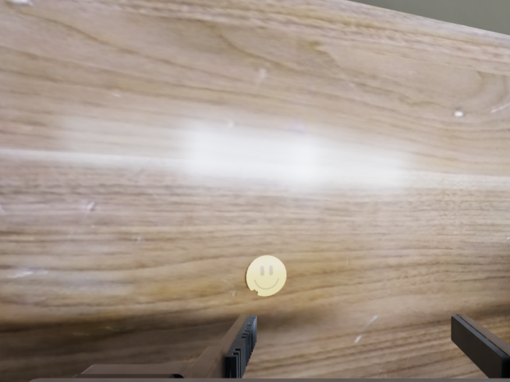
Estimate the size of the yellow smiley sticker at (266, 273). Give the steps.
Physical size ≈ 2.5 cm
Edge pixels: (266, 255), (266, 295)
Size in pixels = 295 - 255 = 40 px
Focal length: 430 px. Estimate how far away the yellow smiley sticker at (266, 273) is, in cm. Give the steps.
Distance from the camera = focal length × physical size / size in pixels = 430 × 2.5 / 40 = 26.9 cm
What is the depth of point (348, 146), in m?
0.28
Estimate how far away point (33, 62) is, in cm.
21.6
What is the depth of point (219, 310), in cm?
25.7
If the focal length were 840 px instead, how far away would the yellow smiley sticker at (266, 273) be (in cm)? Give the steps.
Distance from the camera = focal length × physical size / size in pixels = 840 × 2.5 / 40 = 52.5 cm
